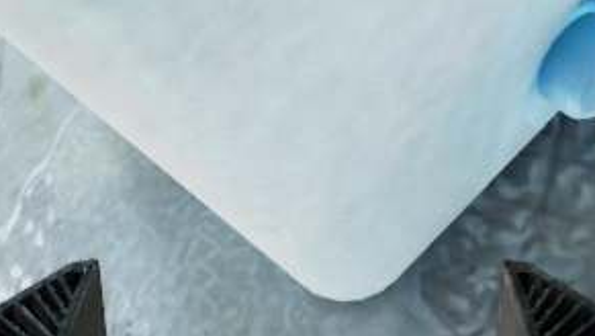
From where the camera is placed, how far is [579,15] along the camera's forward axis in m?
0.327

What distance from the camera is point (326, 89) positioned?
0.266 m

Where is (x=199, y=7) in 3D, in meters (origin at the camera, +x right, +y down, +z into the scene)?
(-0.024, -0.039, 0.220)

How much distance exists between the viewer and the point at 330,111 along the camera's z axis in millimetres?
273

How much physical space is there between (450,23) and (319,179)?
0.211 ft

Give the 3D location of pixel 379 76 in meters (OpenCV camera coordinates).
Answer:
(0.025, -0.028, 0.277)

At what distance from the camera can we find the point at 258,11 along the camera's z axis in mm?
233

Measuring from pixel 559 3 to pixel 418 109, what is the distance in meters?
0.066

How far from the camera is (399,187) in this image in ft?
1.048

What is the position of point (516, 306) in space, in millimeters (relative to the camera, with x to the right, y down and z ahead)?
(37, 23, 153)

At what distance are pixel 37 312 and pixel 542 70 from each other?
0.748 feet

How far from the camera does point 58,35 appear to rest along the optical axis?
0.209 m

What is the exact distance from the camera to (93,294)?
6.39 inches

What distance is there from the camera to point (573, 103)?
327mm

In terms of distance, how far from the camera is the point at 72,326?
14.9 cm
